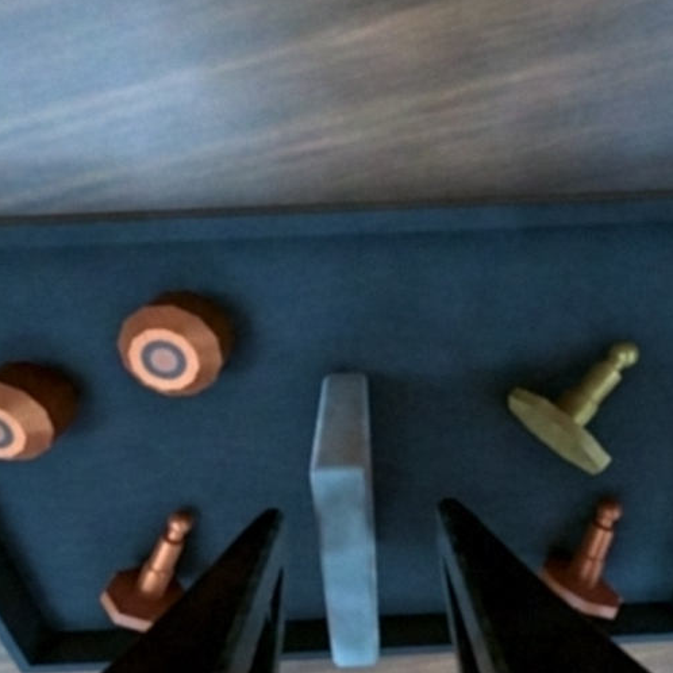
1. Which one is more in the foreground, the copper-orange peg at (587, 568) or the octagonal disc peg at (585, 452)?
the octagonal disc peg
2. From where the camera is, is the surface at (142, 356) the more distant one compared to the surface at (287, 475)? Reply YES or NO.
NO
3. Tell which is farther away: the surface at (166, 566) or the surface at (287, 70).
the surface at (166, 566)
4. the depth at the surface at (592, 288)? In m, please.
0.097 m
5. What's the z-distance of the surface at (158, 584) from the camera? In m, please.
0.125 m
